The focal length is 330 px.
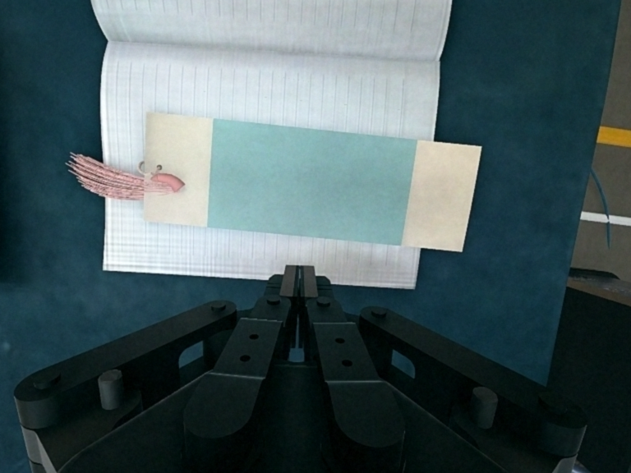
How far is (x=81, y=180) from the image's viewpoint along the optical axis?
200 millimetres

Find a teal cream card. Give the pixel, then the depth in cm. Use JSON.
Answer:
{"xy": [393, 204], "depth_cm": 21.8}

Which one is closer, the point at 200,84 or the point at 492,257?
the point at 200,84

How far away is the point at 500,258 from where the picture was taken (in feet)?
0.772

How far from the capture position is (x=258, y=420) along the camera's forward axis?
0.208 ft

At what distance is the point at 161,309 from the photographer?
8.74 inches

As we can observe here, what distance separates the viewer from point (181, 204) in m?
0.207

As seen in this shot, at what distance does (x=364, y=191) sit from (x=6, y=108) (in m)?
0.240

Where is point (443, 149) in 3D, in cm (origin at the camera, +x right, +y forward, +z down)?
(8.0, 21.5, -5.6)

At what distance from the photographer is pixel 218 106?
0.202 m

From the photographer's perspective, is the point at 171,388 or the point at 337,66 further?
the point at 337,66

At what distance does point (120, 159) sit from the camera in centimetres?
20.2

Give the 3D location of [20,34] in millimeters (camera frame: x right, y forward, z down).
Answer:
(-189, 196, -129)

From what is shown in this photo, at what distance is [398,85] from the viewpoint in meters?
0.211

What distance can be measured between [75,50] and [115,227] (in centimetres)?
11.6

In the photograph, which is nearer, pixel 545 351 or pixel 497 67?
pixel 497 67

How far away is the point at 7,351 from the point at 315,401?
0.266 meters

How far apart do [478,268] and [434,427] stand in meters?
0.190
